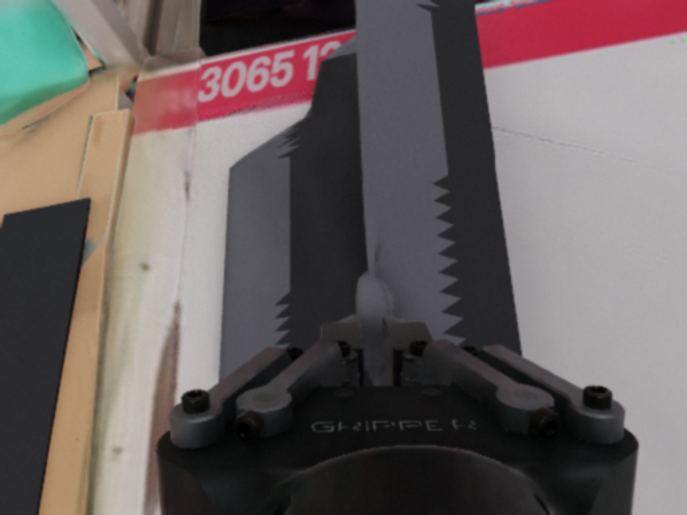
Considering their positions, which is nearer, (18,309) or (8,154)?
(18,309)

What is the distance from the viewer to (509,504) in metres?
0.081

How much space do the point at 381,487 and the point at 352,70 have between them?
44.7 cm

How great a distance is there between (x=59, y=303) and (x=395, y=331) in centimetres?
34.5

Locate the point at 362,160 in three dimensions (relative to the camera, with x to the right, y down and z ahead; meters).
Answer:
(0.009, -0.043, 0.271)

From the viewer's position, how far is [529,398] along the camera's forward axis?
120 mm

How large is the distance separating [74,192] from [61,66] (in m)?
0.122

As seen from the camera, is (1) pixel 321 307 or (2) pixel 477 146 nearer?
(2) pixel 477 146

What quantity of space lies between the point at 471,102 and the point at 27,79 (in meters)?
0.399

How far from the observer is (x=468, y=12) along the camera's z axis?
1.221 feet

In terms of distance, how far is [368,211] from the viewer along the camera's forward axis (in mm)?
260

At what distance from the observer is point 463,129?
1.051ft

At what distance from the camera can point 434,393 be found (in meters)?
0.137

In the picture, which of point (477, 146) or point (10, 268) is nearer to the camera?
point (477, 146)

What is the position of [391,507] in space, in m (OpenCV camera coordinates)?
(0.006, 0.031, 0.076)

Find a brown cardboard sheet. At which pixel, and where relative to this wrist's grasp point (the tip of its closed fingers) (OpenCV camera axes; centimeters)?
(81, 366), offset (-19.1, 5.3, 18.8)

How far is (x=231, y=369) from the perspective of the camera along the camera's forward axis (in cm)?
39.7

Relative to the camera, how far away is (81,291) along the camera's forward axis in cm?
45.2
